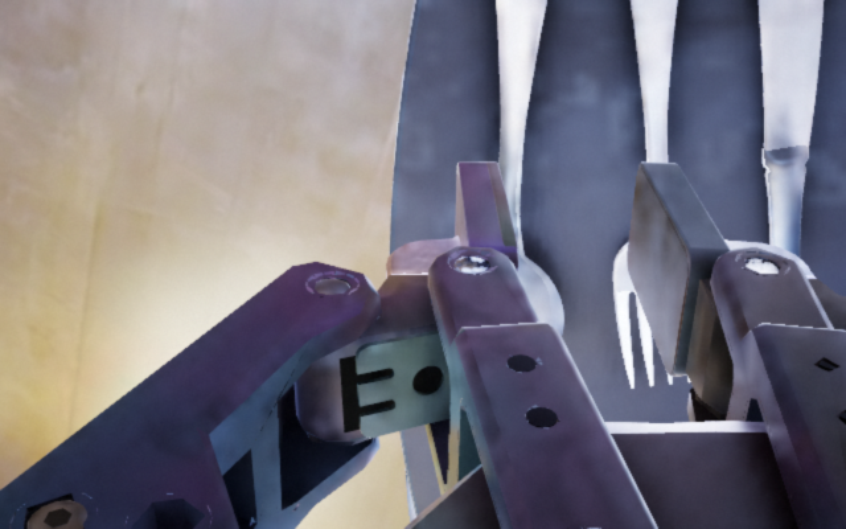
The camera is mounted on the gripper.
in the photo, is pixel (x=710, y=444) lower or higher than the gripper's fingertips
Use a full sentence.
Pixel (x=710, y=444) is lower in the photo.

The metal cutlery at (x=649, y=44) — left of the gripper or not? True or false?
false

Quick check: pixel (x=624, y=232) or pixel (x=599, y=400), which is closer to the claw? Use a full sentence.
Of pixel (x=624, y=232) and pixel (x=599, y=400), the manipulator's fingertips sit nearer to pixel (x=624, y=232).

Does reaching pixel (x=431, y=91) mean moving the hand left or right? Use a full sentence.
To grasp pixel (x=431, y=91), the jaws have to slide left.

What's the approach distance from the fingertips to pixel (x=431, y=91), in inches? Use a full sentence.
Looking down the gripper's axis, the fingertips are behind pixel (x=431, y=91) by 3.8 in.

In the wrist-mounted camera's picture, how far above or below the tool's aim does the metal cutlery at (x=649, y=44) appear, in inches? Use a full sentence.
To bring the jaws onto the metal cutlery at (x=649, y=44) vertically in the wrist view, the gripper should travel 0.2 in up.

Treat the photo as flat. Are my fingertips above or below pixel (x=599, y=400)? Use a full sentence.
In the photo, the fingertips are above pixel (x=599, y=400).

